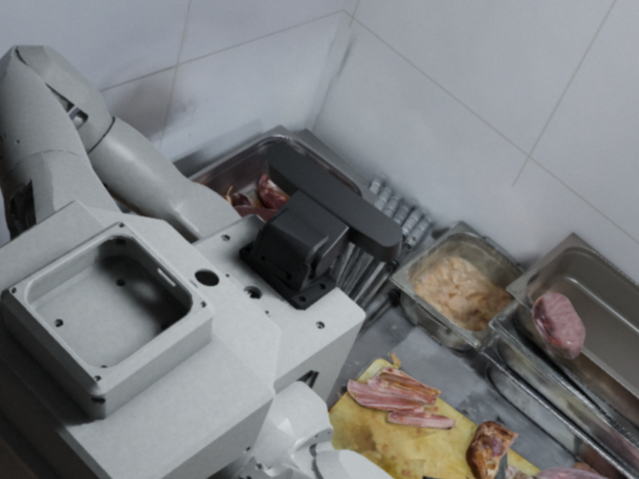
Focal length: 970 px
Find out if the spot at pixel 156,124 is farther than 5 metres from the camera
No.
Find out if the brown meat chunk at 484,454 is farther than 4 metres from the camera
No.
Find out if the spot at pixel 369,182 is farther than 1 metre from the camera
Yes.
